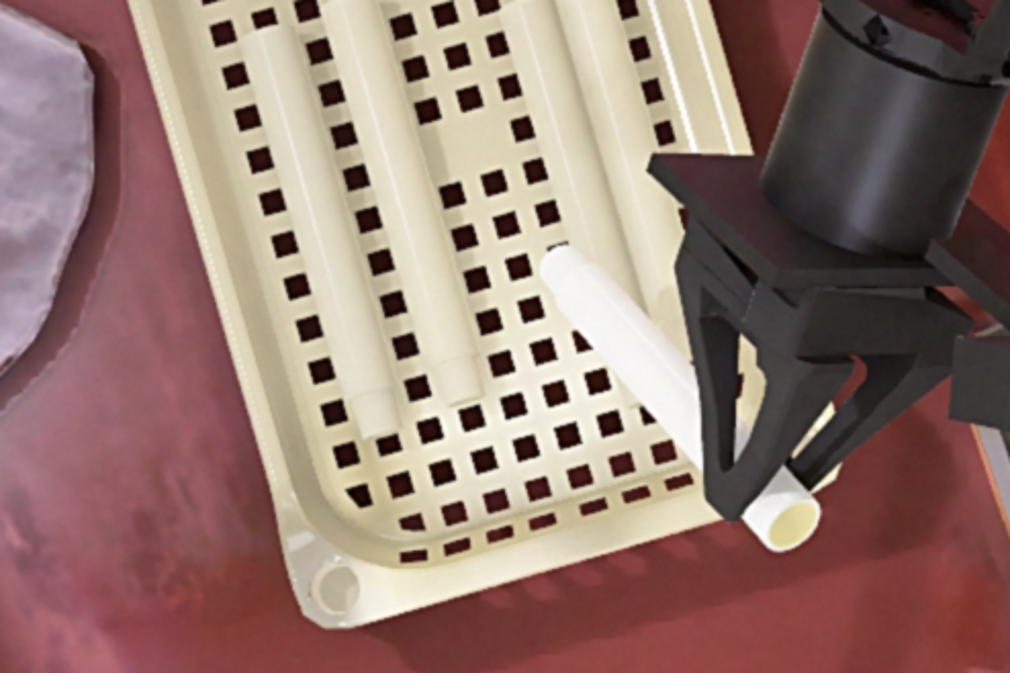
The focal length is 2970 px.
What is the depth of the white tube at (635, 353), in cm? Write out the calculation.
True size ≈ 1.9 cm
Edges: (614, 372), (660, 331)
Apparent size = √((660 − 614)² + (372 − 331)²) = 62 px
Distance = focal length × true size ÷ apparent size = 2970 × 1.9 ÷ 62 = 91.0 cm
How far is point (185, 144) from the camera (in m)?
1.01
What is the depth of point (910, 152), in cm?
80.9
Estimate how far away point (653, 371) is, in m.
0.92
